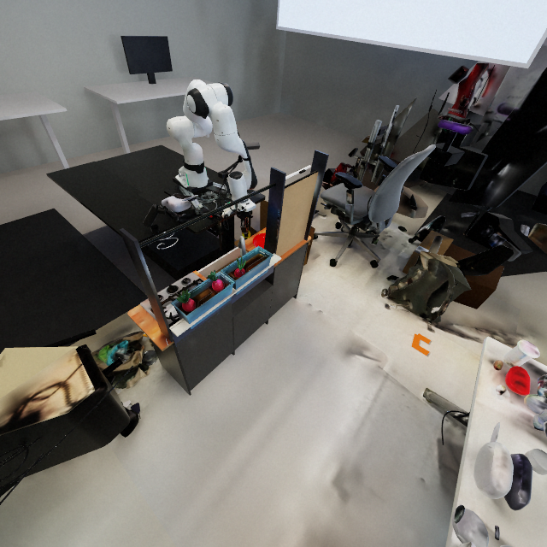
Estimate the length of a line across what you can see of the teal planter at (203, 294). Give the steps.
True span ≈ 11.4 cm
Opposite edges: (197, 285), (211, 307)
Apparent span = √((211 − 197)² + (307 − 285)²) = 26 px
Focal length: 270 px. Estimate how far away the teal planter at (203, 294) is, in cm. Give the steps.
Distance from the camera = focal length × true span ÷ apparent span = 270 × 11.4 ÷ 26 = 118.4 cm
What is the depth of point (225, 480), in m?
1.294
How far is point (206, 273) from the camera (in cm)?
154.9
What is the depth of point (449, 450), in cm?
147.7
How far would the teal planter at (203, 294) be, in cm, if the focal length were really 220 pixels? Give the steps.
Distance from the camera = focal length × true span ÷ apparent span = 220 × 11.4 ÷ 26 = 96.5 cm
